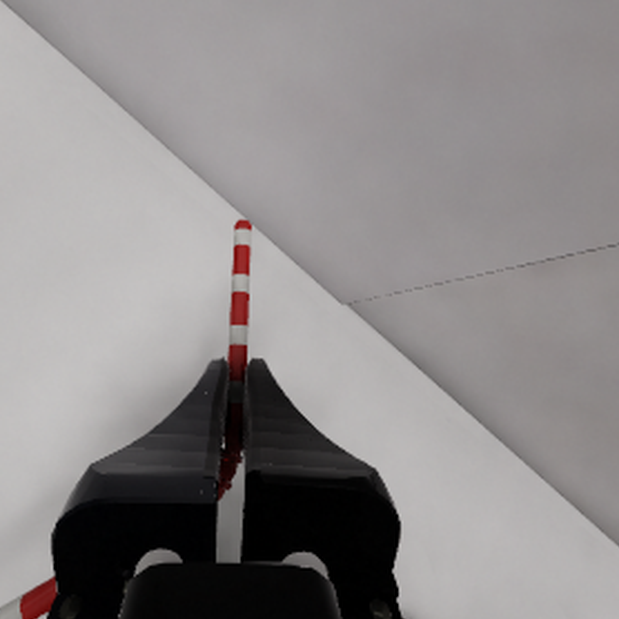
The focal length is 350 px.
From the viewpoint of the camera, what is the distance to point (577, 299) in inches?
6.54

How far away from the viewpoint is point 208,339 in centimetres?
24.1

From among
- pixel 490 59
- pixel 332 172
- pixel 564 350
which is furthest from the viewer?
pixel 564 350

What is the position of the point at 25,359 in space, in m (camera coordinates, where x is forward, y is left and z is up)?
(0.190, 0.180, -0.029)

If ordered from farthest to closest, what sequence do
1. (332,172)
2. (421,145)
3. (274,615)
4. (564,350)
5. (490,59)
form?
(564,350)
(332,172)
(421,145)
(490,59)
(274,615)

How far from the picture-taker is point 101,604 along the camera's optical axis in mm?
54

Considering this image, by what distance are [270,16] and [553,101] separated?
95 mm

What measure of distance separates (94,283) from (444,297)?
0.21 m

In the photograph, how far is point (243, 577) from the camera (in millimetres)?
34

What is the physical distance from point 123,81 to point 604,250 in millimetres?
263

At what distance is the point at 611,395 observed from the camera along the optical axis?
0.21 metres

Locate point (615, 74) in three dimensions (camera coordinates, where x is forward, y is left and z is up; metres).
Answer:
(0.095, -0.070, 0.058)

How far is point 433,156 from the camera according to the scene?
0.14 metres

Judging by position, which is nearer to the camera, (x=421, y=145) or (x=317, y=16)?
(x=317, y=16)

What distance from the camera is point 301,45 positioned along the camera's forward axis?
4.82 inches

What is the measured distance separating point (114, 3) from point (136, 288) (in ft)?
0.53

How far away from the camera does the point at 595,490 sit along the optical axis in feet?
1.01

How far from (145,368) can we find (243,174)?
14.3cm

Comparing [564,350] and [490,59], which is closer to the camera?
[490,59]

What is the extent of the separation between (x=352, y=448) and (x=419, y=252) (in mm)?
161

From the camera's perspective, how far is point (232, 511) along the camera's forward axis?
0.24 meters

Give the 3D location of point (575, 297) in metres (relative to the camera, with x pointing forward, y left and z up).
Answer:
(0.166, -0.099, 0.009)

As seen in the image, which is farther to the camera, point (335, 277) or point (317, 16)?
point (335, 277)
